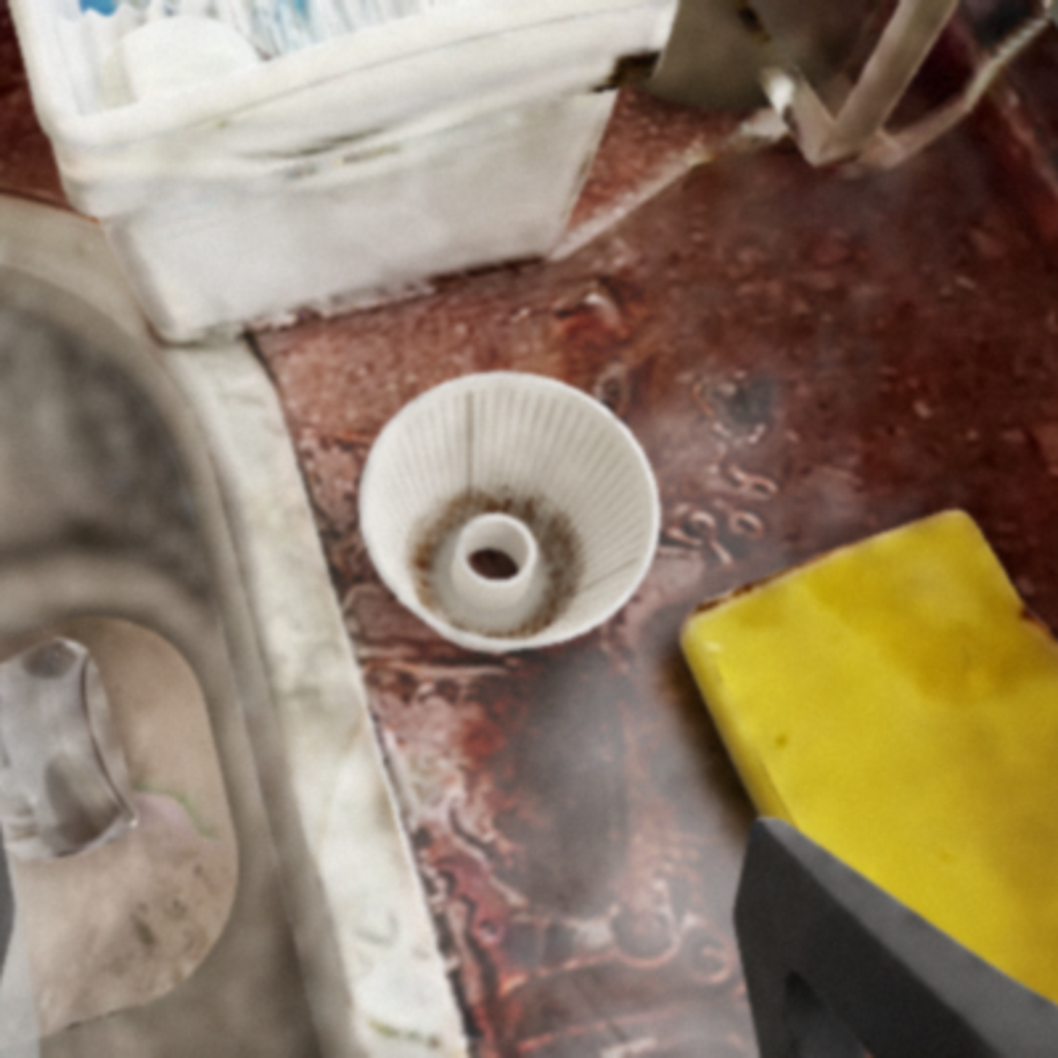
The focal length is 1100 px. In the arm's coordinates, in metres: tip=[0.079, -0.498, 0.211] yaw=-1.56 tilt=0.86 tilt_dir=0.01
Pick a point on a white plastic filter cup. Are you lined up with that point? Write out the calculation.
White plastic filter cup: at (480, 450)
Spot straight below the gripper: (377, 923)
Gap right in the picture ≈ 0.021 m
Gap up in the picture ≈ 0.104 m
Picture right, in the arm's axes = (cos(yaw), sin(yaw)) = (cos(-1.56), sin(-1.56)) = (0.011, -1.000)
Picture up, in the arm's axes = (-sin(yaw), cos(yaw)) = (1.000, 0.011)
Move = gap right × picture right + gap up × picture up = 0.021 × (0.011, -1.000) + 0.104 × (1.000, 0.011) = (0.104, -0.020) m
New position = tip + move = (0.079, -0.498) + (0.104, -0.020) = (0.183, -0.518) m
Length of the move = √(0.104² + (-0.020)²) = 0.106 m
Lined up (within 0.02 m)? 0.106 ≥ 0.02, so no
